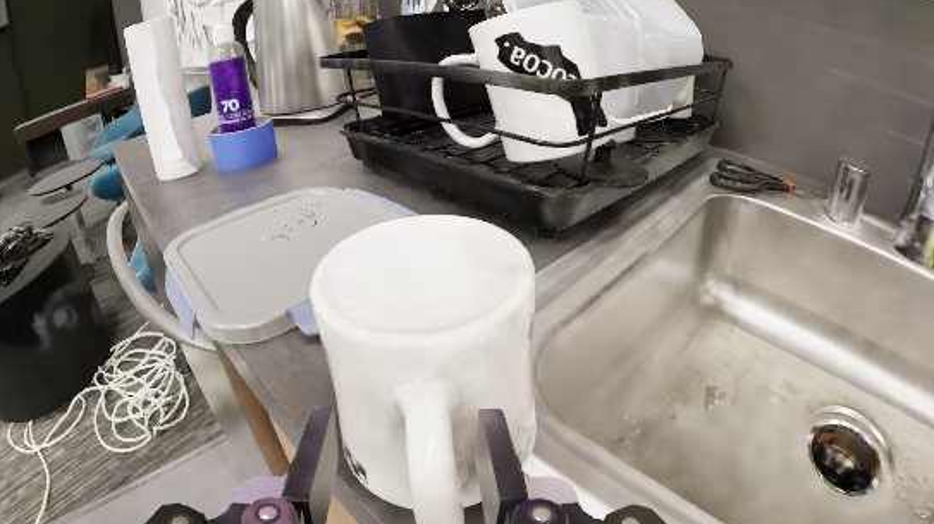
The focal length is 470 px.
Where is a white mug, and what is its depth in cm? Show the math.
Pixel: (420, 282)
Edges: (331, 377), (531, 375)
Span in pixels = sqrt((531 - 331)^2 + (377 - 375)^2) = 200 px
Physical span ≈ 6.7 cm
Distance = focal length * physical span / span in pixels = 470 * 6.7 / 200 = 15.7 cm
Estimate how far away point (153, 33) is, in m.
0.46
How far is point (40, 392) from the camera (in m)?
1.23
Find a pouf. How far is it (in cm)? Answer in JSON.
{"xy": [54, 358], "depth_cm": 126.1}
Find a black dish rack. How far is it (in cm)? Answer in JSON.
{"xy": [566, 86], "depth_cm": 24.7}
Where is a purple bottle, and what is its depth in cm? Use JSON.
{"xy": [236, 78], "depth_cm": 50.3}
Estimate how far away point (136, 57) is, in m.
0.46
